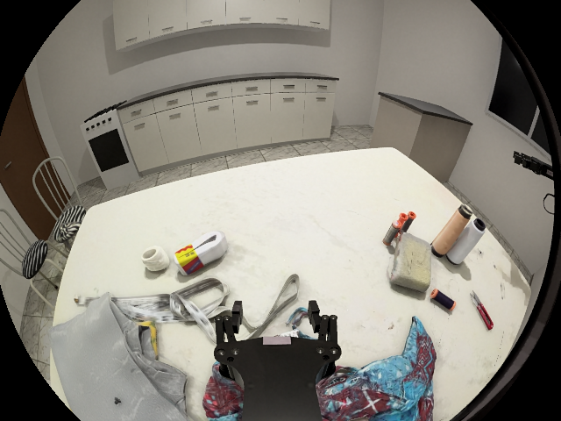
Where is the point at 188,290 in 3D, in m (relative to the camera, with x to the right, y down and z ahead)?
(-0.155, 0.135, 0.295)

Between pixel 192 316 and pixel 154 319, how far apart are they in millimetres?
75

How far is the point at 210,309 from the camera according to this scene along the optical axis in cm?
27.2

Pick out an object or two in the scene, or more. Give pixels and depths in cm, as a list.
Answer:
- folded grey cloth (100, 333): 19.2 cm
- pincushion (401, 259): 30.7 cm
- grey thread spool (392, 232): 34.8 cm
- small white tape roll (159, 260): 31.0 cm
- white elastic pack (197, 258): 31.3 cm
- red thread snips (481, 310): 22.2 cm

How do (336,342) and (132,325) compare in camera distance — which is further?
(132,325)

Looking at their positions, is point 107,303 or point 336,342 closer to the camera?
point 336,342

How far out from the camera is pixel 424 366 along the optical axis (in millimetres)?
175

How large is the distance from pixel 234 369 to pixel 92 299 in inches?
15.25

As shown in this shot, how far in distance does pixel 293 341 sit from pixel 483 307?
0.442m

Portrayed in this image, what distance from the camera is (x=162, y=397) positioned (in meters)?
0.148

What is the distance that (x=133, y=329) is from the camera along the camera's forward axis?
0.212 meters

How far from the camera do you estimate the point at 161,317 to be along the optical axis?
0.839 ft

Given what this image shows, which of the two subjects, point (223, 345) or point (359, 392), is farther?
point (359, 392)

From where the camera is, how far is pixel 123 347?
0.184 m

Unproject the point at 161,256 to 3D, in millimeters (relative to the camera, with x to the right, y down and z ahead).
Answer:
(-219, 85, 317)

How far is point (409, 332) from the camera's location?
23.3 centimetres

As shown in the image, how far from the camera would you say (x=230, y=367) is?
10.0 centimetres
